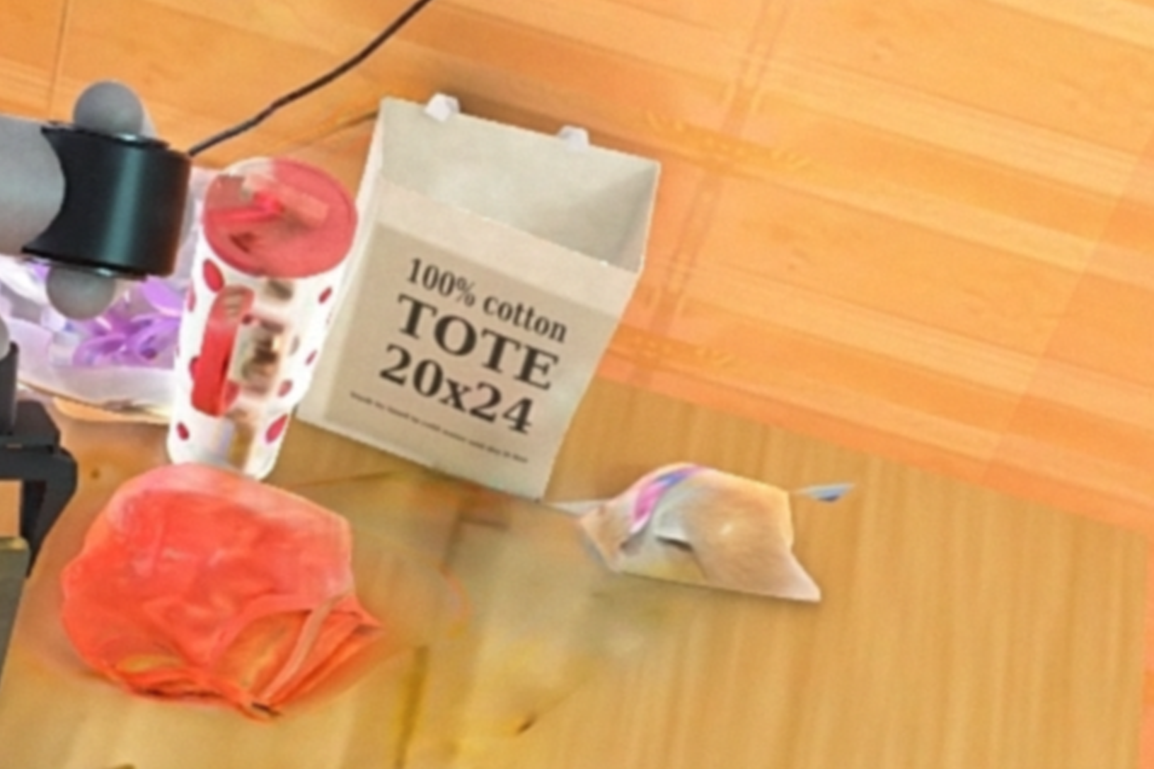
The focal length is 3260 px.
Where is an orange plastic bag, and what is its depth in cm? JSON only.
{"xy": [216, 547], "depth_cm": 214.2}
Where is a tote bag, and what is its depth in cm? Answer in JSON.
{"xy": [482, 383], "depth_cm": 223.1}
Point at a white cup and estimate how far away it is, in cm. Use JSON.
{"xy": [245, 317], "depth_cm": 211.2}
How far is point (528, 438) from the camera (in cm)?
225.4
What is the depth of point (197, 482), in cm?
218.2
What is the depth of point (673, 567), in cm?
227.3
